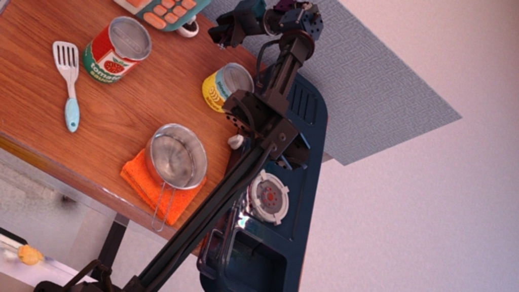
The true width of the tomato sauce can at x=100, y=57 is 0.06 metres.
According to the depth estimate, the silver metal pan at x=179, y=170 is 0.88 metres from the camera.
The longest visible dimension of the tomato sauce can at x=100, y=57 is 0.10 metres.
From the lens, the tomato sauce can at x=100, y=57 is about 0.81 metres away.
